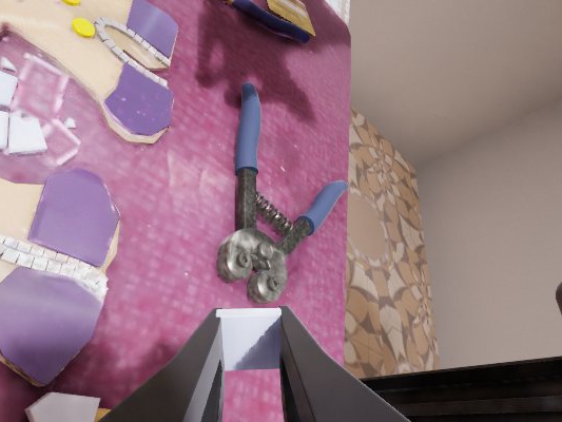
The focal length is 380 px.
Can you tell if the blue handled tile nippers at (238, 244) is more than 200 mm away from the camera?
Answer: Yep
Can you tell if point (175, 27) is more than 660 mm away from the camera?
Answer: Nope
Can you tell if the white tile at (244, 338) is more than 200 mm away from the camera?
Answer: Nope
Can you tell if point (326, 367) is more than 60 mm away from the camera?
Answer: Yep
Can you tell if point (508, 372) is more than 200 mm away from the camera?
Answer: Yep
